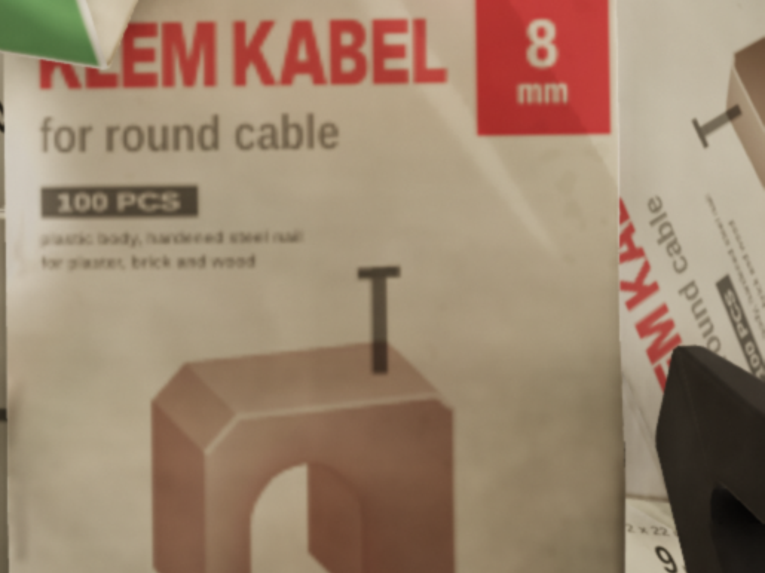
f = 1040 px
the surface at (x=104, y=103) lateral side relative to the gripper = left
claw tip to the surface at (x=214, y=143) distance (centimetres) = 2.9
